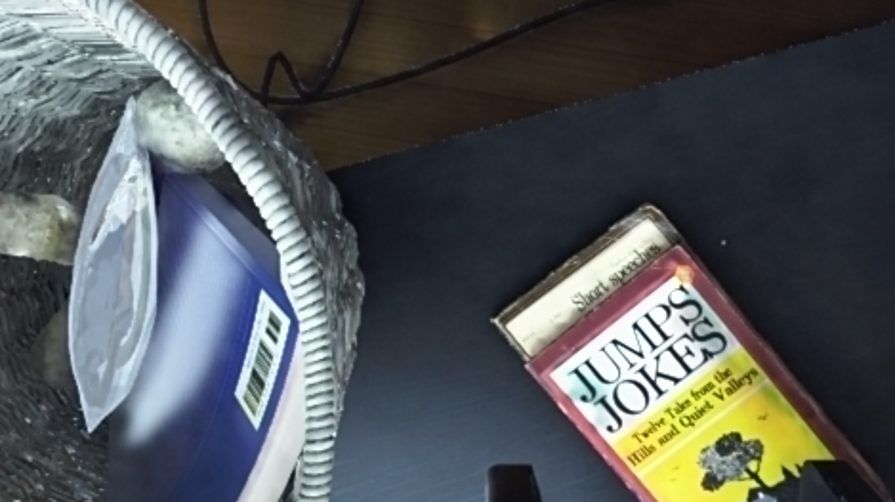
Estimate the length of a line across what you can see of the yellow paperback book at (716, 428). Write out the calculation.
Actual size ~ 10.4 cm
Opposite edges: (635, 496), (789, 369)
Size in the image = sqrt((789 - 635)**2 + (496 - 369)**2) = 200 px
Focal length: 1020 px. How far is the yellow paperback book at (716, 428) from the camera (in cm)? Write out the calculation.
Depth = focal length * actual size / size in the image = 1020 * 10.4 / 200 = 53.0 cm
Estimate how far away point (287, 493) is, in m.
0.38
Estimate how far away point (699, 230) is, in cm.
54.5
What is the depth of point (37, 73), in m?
0.46
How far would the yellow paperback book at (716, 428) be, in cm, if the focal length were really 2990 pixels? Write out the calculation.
Depth = focal length * actual size / size in the image = 2990 * 10.4 / 200 = 155.5 cm
